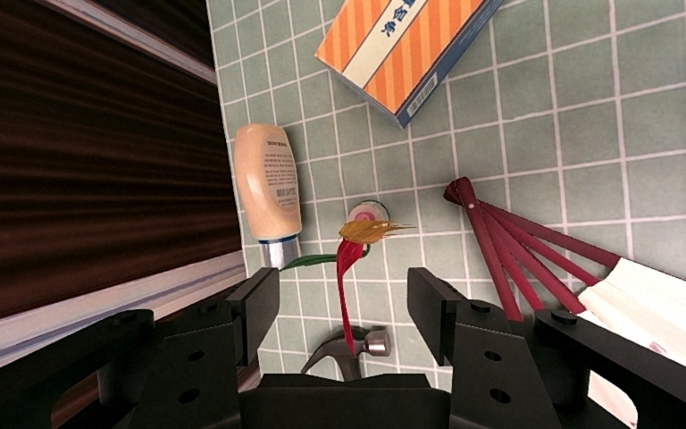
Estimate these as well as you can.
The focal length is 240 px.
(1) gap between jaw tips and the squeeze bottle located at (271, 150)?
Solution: 176 millimeters
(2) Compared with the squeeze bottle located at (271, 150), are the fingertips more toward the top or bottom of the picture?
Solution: bottom
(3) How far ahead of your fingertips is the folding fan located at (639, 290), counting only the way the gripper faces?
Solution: 68 millimeters
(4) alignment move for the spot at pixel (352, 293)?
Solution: 10 millimeters to the right and 71 millimeters down
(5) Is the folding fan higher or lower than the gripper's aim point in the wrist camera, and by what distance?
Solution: 29 millimeters down
